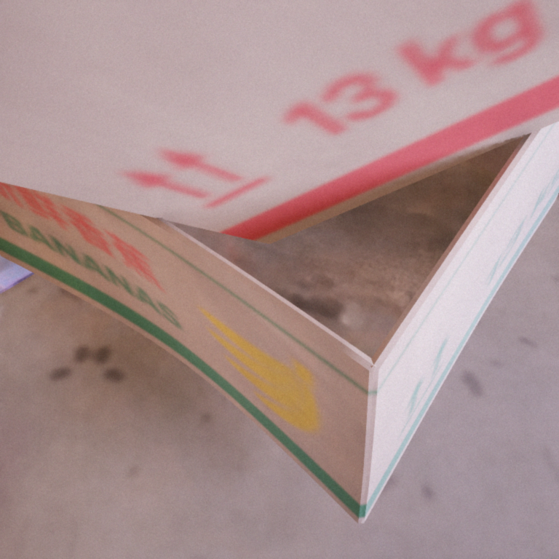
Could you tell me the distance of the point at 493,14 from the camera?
0.680 ft

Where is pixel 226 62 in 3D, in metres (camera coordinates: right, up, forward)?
(-0.017, 0.071, 0.200)

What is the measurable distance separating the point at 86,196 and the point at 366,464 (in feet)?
0.641

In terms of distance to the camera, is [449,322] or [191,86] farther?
[449,322]

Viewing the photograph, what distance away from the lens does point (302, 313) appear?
0.864ft

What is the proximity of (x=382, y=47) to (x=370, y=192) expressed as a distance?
5.53 inches

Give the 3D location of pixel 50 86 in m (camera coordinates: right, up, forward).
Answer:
(-0.072, 0.061, 0.191)

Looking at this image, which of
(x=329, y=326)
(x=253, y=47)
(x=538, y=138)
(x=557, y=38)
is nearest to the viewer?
(x=253, y=47)

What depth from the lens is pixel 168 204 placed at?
30.0cm

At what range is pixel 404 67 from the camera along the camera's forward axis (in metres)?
0.227

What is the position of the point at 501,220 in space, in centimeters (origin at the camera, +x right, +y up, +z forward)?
(12.4, 3.3, 33.8)

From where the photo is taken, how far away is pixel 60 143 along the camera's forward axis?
22.3 centimetres

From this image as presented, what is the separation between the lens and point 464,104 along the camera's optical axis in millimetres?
267

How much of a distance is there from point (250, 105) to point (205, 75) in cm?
2.9

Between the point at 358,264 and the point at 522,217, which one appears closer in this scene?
the point at 522,217

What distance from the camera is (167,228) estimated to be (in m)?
0.307

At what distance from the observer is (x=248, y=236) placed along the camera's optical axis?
375 mm

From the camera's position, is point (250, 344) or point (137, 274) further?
point (137, 274)

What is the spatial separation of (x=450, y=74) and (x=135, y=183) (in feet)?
0.460

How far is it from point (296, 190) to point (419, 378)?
124 millimetres

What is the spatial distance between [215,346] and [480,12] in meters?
0.260

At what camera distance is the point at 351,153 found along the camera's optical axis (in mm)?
290

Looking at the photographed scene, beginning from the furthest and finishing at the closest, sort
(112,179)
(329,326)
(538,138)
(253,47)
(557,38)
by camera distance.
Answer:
(329,326) > (538,138) > (112,179) > (557,38) > (253,47)
